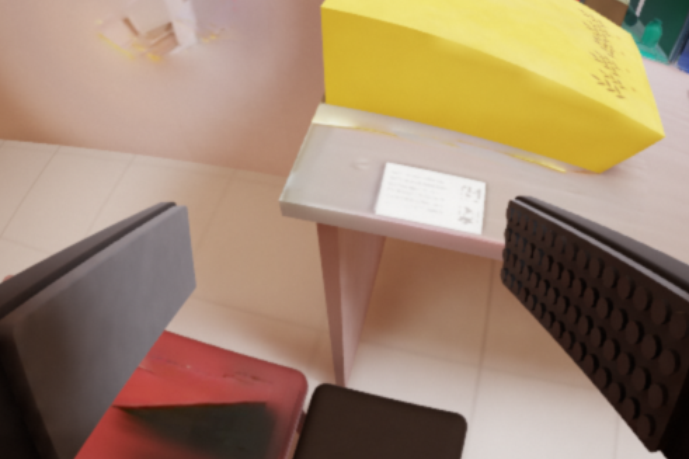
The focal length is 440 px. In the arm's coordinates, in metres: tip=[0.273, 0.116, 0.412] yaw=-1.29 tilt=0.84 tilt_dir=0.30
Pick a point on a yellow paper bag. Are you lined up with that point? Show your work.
Yellow paper bag: pixel (522, 86)
Spot straight below the gripper: (348, 442)
Error right in the picture ~ 0.143 m
Error up in the picture ~ 0.203 m
Picture right, in the arm's axes = (cos(yaw), sin(yaw)) = (cos(-1.29), sin(-1.29)) = (0.277, -0.961)
Picture up, in the arm's axes = (-sin(yaw), cos(yaw)) = (0.961, 0.277)
Move = error right * picture right + error up * picture up = 0.143 * (0.277, -0.961) + 0.203 * (0.961, 0.277) = (0.235, -0.081) m
Target = tip + move = (0.273, 0.116) + (0.235, -0.081) = (0.508, 0.035) m
Distance to move = sqrt(0.235**2 + (-0.081)**2) = 0.249 m
Lined up (within 0.02 m)? 0.249 >= 0.02, so no
